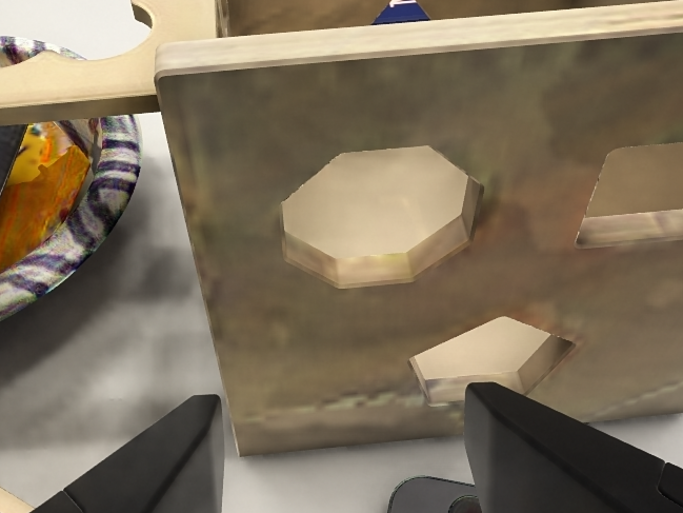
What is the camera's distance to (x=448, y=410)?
0.216 metres

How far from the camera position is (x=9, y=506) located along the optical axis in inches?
5.97

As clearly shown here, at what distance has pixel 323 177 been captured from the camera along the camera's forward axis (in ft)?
0.970

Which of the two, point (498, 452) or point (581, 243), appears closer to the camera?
point (498, 452)

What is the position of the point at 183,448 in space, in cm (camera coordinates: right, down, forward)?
(-1.8, 2.2, 8.5)

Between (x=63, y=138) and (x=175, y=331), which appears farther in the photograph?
(x=63, y=138)

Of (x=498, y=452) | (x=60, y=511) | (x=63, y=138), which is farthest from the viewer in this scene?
(x=63, y=138)

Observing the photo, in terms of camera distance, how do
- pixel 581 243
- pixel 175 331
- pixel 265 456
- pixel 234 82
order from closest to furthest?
pixel 234 82 → pixel 581 243 → pixel 265 456 → pixel 175 331

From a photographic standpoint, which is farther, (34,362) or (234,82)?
(34,362)

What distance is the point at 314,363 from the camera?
18.8 cm

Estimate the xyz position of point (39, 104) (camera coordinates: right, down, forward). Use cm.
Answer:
(-5.3, -2.7, 12.8)

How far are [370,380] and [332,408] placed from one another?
0.017 m

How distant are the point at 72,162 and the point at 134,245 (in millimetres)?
39

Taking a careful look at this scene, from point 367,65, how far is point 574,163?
4.8 cm

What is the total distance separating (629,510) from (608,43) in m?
0.082

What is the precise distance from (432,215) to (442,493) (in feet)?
0.361

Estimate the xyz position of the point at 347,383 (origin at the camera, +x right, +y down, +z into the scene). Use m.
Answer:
(0.002, 0.034, 0.198)

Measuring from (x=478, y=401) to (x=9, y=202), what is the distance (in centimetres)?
21.6

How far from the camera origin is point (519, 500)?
89 mm

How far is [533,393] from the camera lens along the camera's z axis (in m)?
0.214

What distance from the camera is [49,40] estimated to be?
365 mm

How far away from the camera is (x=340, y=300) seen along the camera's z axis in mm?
169

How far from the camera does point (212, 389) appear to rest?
240 millimetres
